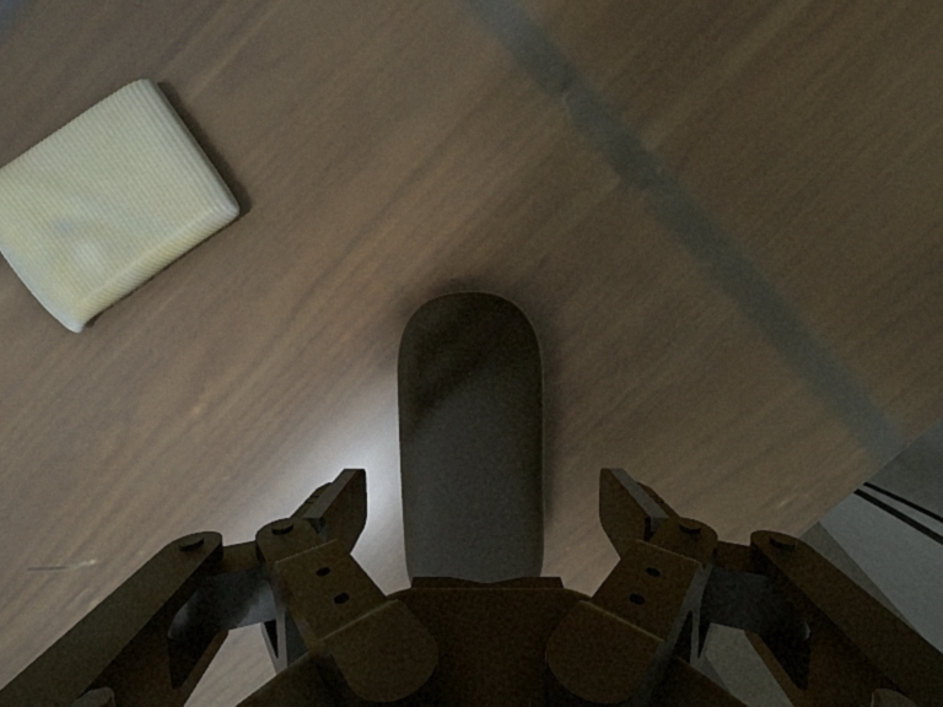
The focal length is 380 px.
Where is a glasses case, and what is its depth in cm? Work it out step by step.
Location: (473, 366)
Opposite edges: (399, 439), (543, 434)
Size in pixels = sqrt((543 - 399)^2 + (439 - 434)^2) = 144 px
True size: about 6.6 cm
Distance from the camera = focal length * true size / size in pixels = 380 * 6.6 / 144 = 17.4 cm
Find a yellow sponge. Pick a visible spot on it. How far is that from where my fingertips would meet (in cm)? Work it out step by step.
Where the fingertips would meet: at (482, 488), depth: about 14.6 cm
Yellow sponge: at (117, 195), depth: about 17.8 cm
Ahead = object depth - fingertip depth = 17.8 - 14.6 = 3.2 cm
Right of the fingertips: about -17.0 cm
Down from the fingertips: about -12.4 cm
Straight-line distance = sqrt(ahead^2 + right^2 + down^2) = sqrt(3.2^2 + (-17.0)^2 + (-12.4)^2) = 21.3 cm
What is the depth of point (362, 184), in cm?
19.4
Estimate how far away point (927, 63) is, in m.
0.189
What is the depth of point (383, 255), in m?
0.197
